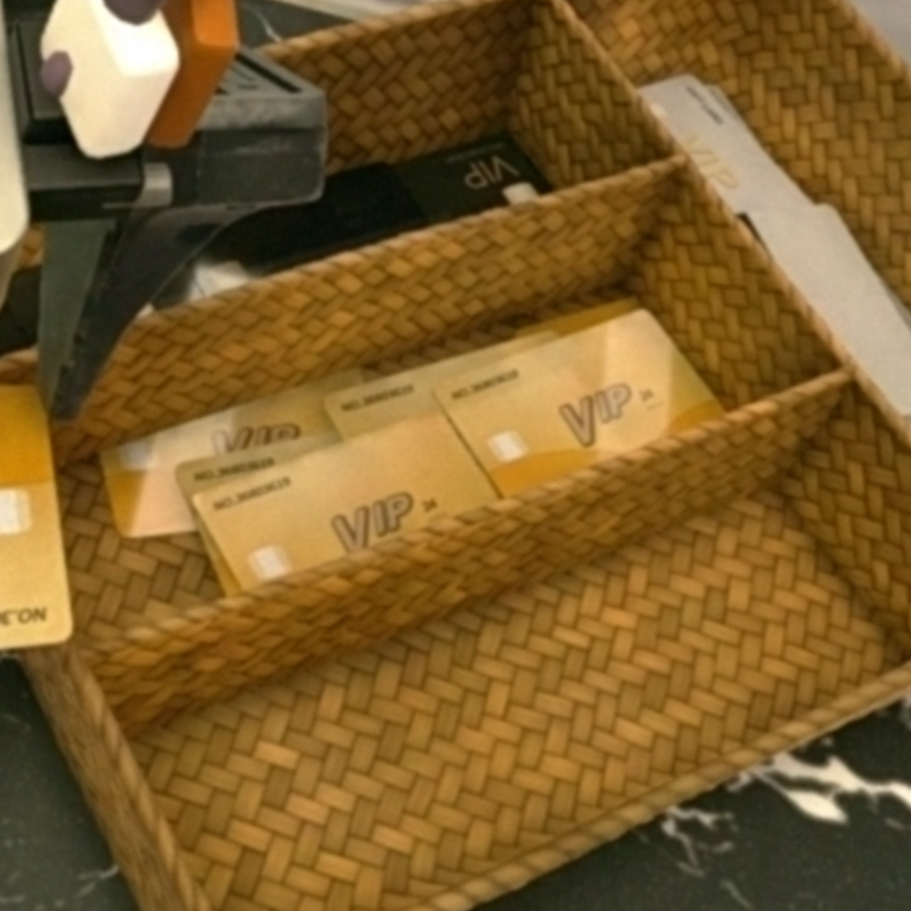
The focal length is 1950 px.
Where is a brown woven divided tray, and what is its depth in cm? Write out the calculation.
Location: (686, 658)
Edge pixels: (377, 18), (744, 771)
Span in pixels = √((744 - 377)² + (771 - 18)²) = 838 px
Actual span ≈ 25.0 cm
Depth = focal length · actual span / span in pixels = 1950 · 25.0 / 838 = 58.2 cm
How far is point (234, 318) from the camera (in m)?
0.534
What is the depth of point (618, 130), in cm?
61.7
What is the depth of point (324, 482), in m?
0.561
